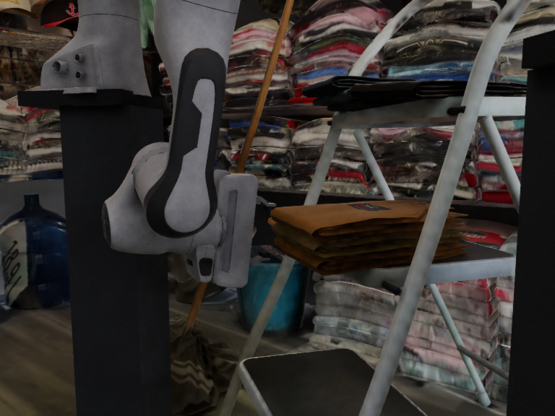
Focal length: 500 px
Tell which is farther away: the surface at <175, 336> or the mustard pants at <376, 217>. Reply in plain English.
Answer: Probably the surface at <175, 336>.
the depth at the surface at <474, 114>? Reply in plain English.
Answer: That's 0.659 metres.
Which is the far one, the surface at <367, 250> or the surface at <98, 260>? Reply in plain English.
Answer: The surface at <98, 260> sits farther back.
